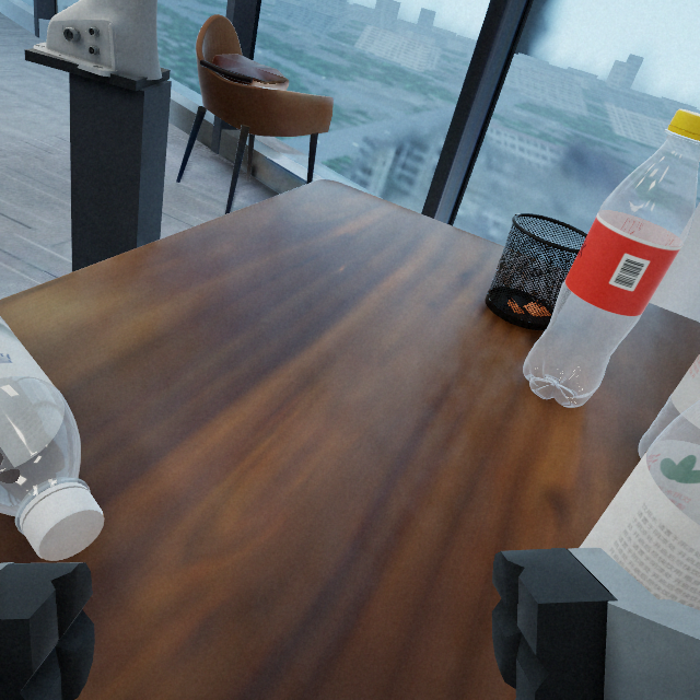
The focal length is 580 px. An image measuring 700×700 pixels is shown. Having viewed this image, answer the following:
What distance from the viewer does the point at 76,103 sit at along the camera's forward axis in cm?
109.5

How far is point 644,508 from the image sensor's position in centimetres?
24.4

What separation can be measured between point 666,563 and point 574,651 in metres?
0.20

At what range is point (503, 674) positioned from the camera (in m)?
0.08

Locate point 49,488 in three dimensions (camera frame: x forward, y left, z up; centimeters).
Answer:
(26.1, 13.4, -6.2)

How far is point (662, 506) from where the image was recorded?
0.773 ft

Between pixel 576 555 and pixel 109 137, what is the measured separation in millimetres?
1232

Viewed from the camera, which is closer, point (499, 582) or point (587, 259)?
point (499, 582)

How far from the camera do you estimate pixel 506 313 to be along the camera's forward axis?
62.2 cm

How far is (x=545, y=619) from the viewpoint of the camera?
0.224ft

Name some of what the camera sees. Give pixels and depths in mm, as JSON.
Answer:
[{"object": "black mesh pen holder", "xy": [521, 318], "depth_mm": 636}, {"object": "red label bottle", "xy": [579, 353], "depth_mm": 480}]

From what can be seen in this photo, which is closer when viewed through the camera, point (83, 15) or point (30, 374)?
point (30, 374)

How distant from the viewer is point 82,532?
264mm

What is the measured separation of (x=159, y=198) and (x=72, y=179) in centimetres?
18.2

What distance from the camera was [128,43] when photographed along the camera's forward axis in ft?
3.44

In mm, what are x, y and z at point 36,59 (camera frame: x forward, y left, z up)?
(1047, 562, 521)

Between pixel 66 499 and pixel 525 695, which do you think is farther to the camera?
pixel 66 499

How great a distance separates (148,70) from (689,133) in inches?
39.20
